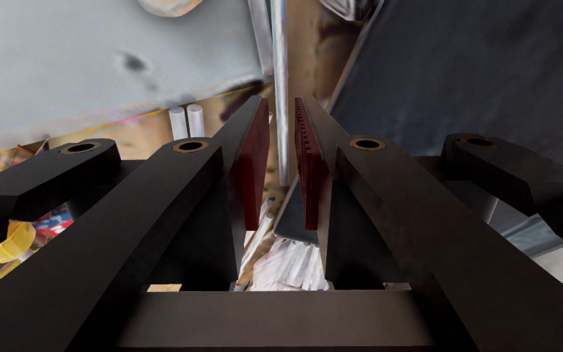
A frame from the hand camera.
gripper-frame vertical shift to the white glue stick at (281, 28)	39 mm up.
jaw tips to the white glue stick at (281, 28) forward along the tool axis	14 mm.
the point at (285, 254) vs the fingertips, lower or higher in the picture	Lower.
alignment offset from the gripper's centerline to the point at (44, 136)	123 mm left; 11 mm down.
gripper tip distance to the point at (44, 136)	124 mm.
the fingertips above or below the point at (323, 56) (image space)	Below.
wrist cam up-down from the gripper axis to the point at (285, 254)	153 mm down.
